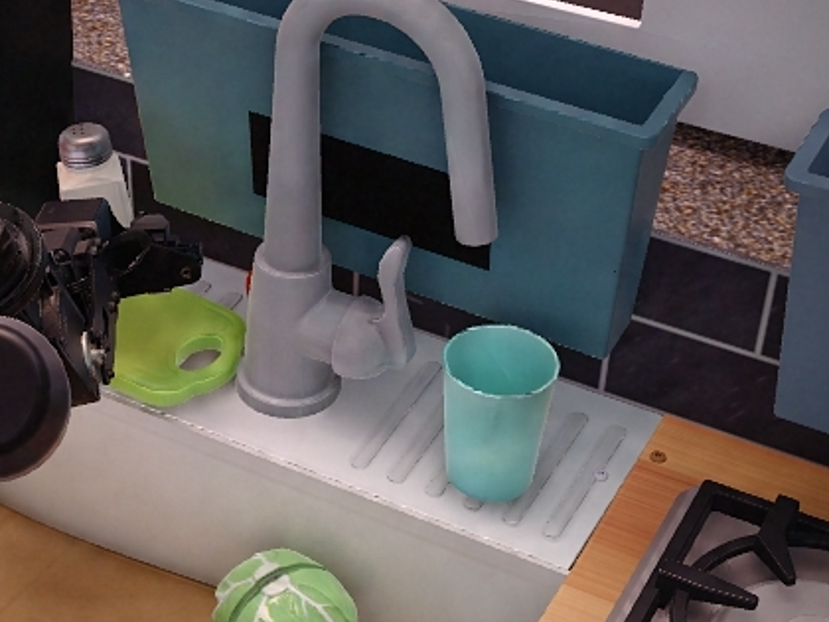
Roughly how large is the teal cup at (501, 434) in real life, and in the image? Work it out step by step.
Actual span ≈ 7.7 cm
Edges: (501, 324), (501, 501)
Span in pixels = 501 - 324 = 177 px
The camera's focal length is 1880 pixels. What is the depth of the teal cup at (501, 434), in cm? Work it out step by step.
Distance = focal length × actual span / span in pixels = 1880 × 7.7 / 177 = 81.8 cm
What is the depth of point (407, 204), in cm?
81.7
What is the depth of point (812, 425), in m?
0.77
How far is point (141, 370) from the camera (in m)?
0.88
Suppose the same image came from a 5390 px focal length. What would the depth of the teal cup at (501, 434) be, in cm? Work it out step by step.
Distance = focal length × actual span / span in pixels = 5390 × 7.7 / 177 = 234.5 cm
